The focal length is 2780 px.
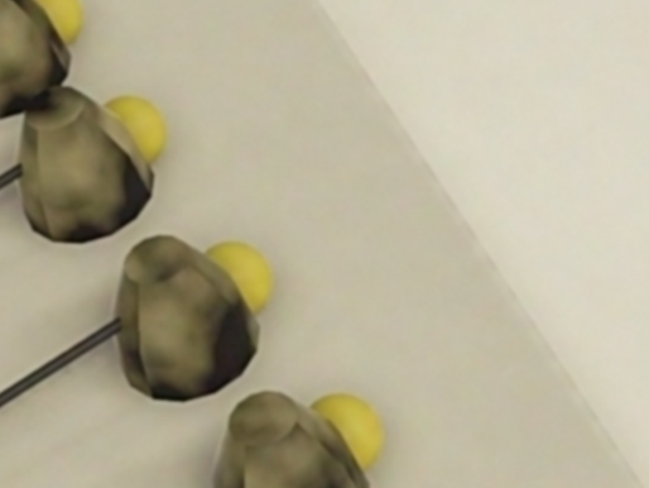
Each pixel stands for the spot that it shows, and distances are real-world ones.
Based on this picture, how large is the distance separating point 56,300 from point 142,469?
0.105ft

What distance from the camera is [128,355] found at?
333 millimetres

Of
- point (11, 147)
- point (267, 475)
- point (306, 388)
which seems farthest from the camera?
point (11, 147)

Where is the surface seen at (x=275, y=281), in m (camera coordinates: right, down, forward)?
(-0.006, 0.005, 0.344)

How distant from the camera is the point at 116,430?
33.4 cm

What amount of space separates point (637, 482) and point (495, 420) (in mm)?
19

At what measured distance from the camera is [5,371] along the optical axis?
344 mm

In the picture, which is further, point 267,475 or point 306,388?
point 306,388

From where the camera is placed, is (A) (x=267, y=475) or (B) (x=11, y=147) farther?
(B) (x=11, y=147)

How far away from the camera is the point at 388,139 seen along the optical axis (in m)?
0.357

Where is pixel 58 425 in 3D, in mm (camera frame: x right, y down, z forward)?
(-32, 22, 336)

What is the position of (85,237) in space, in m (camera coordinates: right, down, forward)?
(-0.031, -0.001, 0.356)

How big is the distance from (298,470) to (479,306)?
3.9 centimetres

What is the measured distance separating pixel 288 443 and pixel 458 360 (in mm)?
31

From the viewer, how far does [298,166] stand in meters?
0.357

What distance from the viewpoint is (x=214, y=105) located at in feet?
1.209

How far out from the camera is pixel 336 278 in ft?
1.124

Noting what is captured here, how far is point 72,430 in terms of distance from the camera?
1.099 ft

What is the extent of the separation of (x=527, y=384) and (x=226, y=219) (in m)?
0.050

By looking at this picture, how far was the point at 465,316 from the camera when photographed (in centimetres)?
33.4

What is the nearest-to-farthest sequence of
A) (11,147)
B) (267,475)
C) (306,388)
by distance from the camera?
(267,475) → (306,388) → (11,147)

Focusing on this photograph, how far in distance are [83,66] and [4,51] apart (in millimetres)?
14
